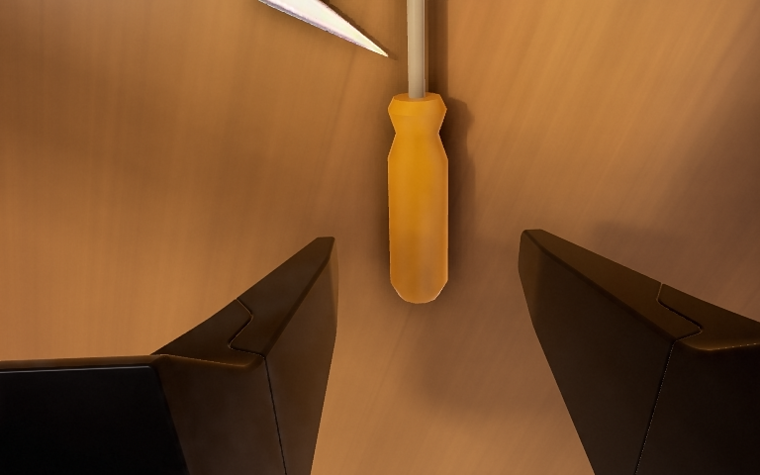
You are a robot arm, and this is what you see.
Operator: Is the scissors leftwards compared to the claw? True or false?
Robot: True.
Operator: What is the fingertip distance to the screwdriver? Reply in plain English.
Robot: Close to 3.0 cm.
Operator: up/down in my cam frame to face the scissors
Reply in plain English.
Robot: Go up.
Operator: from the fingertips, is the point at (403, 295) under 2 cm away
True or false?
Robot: False.
